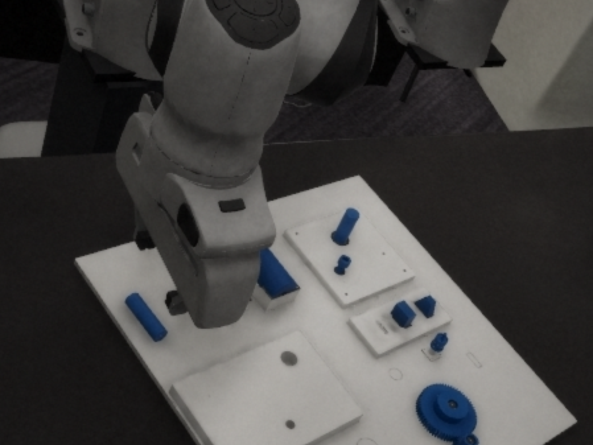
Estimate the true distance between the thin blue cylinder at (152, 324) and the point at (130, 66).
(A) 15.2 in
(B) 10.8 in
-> A
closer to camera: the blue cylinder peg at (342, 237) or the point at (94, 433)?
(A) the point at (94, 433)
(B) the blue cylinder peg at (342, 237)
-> A
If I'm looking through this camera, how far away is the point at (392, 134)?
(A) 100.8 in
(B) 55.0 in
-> A
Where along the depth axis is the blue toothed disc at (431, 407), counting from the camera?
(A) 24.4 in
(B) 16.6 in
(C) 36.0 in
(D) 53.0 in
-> C
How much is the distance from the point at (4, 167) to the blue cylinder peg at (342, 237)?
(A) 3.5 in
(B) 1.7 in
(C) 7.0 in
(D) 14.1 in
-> D
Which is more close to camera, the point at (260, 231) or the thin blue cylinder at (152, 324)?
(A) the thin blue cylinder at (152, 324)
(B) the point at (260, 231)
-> B
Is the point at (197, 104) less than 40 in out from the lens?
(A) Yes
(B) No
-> A
